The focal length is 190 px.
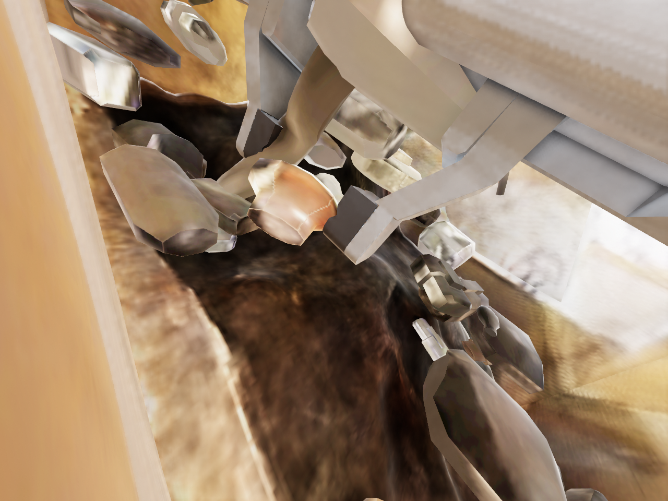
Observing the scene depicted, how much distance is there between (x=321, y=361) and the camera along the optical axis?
0.322 feet

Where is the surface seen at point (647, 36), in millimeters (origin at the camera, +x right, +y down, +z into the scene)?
(36, -24, 22)

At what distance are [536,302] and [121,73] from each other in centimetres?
32.9

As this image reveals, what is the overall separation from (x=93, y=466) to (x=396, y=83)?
0.08 metres

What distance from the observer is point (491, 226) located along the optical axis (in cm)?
18.5

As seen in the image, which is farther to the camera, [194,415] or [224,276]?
[224,276]

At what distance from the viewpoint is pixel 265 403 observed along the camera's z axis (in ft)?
0.27

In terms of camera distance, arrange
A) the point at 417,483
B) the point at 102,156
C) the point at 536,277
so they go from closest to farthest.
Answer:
1. the point at 102,156
2. the point at 417,483
3. the point at 536,277

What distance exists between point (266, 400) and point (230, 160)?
0.580 ft

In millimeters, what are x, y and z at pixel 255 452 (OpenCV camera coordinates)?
(-29, 75, 72)

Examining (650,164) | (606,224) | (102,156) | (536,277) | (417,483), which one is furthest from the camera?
(536,277)

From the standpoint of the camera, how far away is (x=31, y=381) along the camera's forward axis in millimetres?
15

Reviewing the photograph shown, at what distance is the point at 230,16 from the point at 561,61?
0.24 metres

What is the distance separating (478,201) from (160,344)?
25.0 cm

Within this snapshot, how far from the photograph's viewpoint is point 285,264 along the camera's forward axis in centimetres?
13.8

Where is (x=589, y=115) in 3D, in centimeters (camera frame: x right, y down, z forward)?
(3.6, -1.9, 2.8)

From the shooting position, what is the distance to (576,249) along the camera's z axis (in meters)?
0.15

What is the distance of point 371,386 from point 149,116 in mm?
239

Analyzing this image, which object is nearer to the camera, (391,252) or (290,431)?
(290,431)

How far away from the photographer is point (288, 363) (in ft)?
0.29

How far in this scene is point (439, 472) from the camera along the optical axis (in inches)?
4.52

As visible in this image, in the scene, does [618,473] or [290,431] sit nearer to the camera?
[290,431]

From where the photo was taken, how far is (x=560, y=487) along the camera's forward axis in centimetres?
7.1
